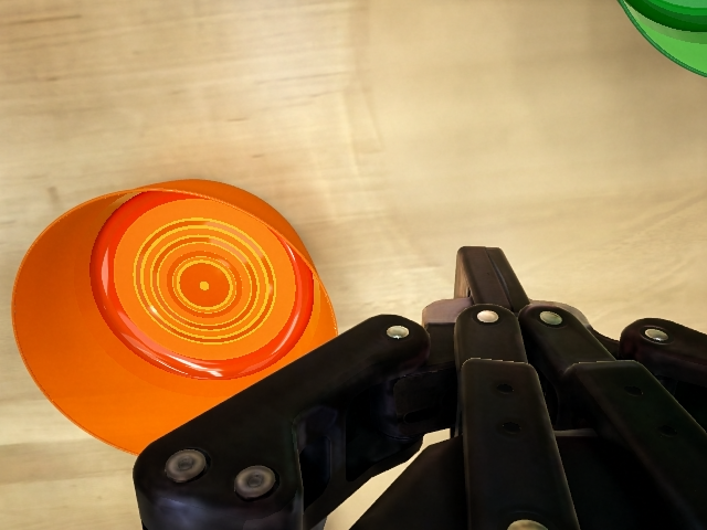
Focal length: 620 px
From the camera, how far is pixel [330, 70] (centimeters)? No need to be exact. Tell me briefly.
The z-distance from the camera to pixel [330, 70] is 23 centimeters.
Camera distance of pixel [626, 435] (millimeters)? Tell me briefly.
The estimated depth of pixel [626, 435] from the camera is 84 millimeters.
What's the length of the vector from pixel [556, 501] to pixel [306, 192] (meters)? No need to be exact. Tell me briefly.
The vector from pixel [556, 501] to pixel [306, 192] has a length of 0.20 meters.
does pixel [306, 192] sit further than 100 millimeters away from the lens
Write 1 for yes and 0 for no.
1
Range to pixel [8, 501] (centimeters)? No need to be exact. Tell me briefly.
The camera is separated from pixel [8, 501] by 33 centimeters.
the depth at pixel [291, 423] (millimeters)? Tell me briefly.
The z-distance from the camera to pixel [291, 423] is 92 millimeters.
